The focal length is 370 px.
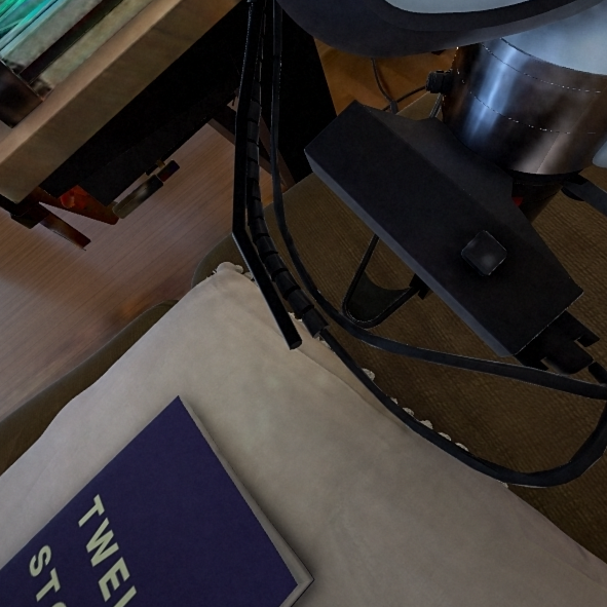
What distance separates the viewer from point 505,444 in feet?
1.08

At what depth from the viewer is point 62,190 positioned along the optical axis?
1.240 ft

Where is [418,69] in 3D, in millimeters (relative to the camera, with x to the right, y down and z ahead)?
(375, -763, 1221)

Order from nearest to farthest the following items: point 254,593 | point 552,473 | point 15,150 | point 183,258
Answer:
point 552,473
point 254,593
point 15,150
point 183,258

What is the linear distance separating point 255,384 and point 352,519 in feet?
0.38

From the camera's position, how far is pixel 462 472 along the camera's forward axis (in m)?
0.26

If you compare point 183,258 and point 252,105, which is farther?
point 183,258

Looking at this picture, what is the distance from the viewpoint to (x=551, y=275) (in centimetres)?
14.6

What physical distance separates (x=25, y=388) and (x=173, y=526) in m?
1.33

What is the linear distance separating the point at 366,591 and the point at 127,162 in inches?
17.05

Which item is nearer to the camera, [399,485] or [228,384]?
[399,485]

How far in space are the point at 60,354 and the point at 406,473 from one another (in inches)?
52.86

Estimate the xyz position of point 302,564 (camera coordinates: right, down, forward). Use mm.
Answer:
(-1, 148, 208)

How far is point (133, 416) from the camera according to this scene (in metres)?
0.30

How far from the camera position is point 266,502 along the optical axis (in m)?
0.23

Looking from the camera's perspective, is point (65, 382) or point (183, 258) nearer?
point (65, 382)

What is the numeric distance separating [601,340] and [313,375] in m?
0.27

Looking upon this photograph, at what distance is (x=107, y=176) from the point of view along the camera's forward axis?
0.40 metres

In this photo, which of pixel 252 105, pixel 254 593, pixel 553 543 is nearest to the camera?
pixel 254 593

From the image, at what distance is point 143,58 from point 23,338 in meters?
1.39

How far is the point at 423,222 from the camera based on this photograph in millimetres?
166

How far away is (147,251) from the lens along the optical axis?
1.31 m

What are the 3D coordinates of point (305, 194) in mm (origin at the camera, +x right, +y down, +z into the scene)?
(3, -148, 508)
